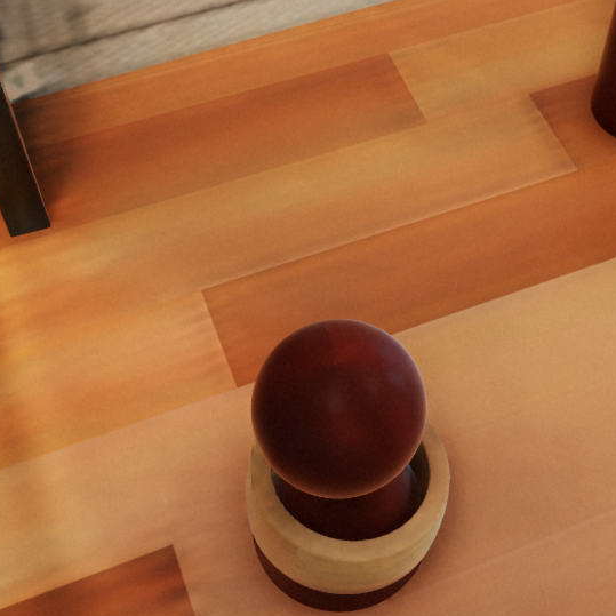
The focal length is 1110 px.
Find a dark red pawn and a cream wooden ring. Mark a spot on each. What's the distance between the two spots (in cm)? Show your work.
Dark red pawn: at (316, 382), depth ≈ 18.2 cm
Cream wooden ring: at (303, 562), depth ≈ 21.3 cm
Gap in the image plane ≈ 3.9 cm
Depth gap = 21.3 − 18.2 = 3.1 cm
Straight-line distance = √(gap in the image plane² + depth gap²) = √(3.9² + 3.1²) = 5.0 cm
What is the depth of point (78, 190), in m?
0.29
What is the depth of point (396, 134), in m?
0.31
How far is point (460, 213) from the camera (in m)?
0.29
